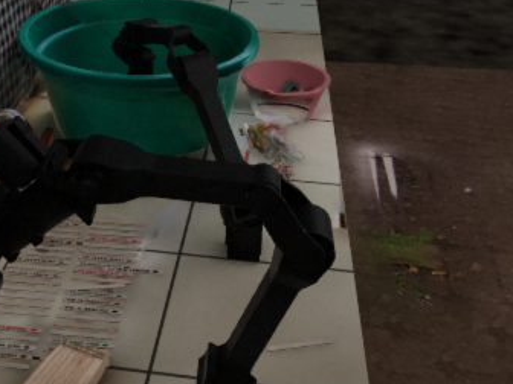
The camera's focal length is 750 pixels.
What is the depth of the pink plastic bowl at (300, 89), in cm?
185.5
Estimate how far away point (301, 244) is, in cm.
80.8
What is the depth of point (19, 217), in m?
0.847
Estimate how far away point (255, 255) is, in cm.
140.3
